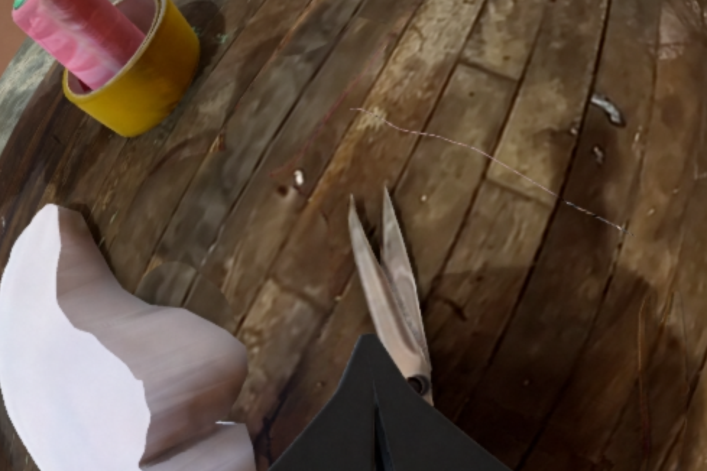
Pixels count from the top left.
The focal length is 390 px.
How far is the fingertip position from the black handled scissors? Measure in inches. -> 1.9
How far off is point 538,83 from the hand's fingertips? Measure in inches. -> 6.0
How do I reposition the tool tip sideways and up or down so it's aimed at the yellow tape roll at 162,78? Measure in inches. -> left: 4.6 / up: 2.7
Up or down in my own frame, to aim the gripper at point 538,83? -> up
